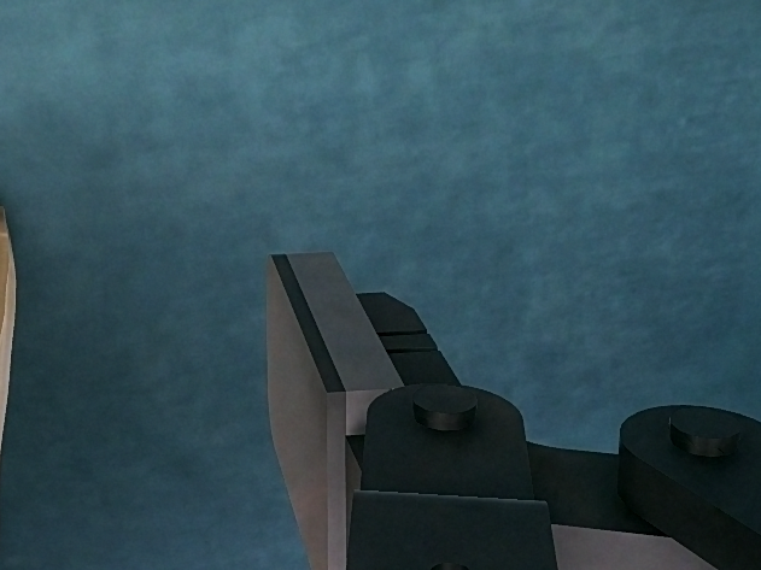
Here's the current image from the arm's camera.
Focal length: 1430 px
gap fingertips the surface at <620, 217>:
354 mm
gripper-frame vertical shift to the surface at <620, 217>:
86 mm down
